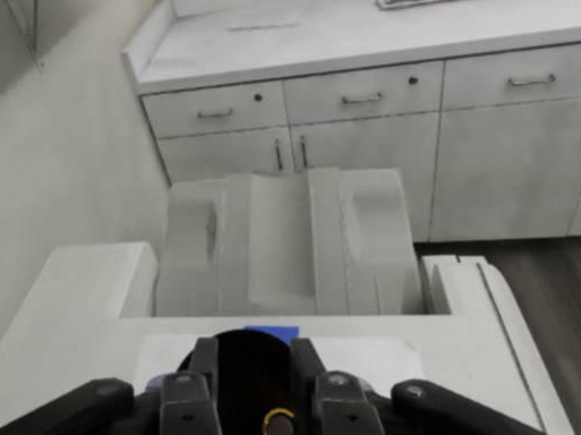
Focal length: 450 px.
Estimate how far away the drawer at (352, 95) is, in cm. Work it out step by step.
Actual size ≈ 44.5 cm
Opposite edges: (285, 104), (441, 85)
Size in the image = √((441 - 285)² + (104 - 85)²) = 157 px
Distance = focal length · actual size / size in the image = 450 · 44.5 / 157 = 127.5 cm
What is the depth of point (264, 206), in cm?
65.7
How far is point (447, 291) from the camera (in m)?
0.474
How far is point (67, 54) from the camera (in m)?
1.067
